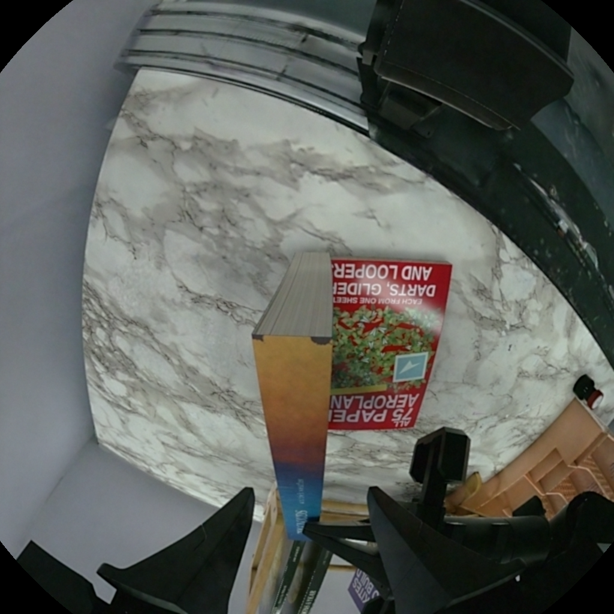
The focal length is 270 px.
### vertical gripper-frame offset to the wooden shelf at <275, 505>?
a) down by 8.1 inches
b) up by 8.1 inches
a

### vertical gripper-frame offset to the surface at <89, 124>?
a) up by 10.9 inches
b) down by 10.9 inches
a

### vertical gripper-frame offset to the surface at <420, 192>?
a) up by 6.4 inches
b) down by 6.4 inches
a

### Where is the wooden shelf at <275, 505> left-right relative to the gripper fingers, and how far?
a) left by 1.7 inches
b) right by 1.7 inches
a

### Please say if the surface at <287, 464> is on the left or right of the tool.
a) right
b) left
b

